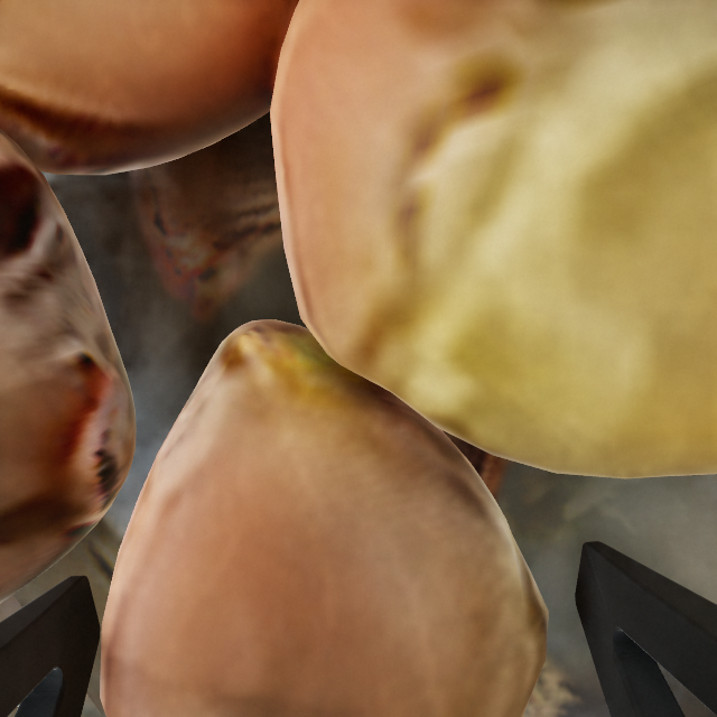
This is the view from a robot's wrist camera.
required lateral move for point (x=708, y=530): right
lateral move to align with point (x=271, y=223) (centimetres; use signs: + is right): -1.4
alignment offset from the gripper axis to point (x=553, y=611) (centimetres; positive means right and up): (5.0, -2.8)
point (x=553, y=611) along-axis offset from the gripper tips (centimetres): 1.9
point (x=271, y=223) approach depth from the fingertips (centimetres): 6.2
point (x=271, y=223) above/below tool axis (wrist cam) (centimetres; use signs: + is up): 5.4
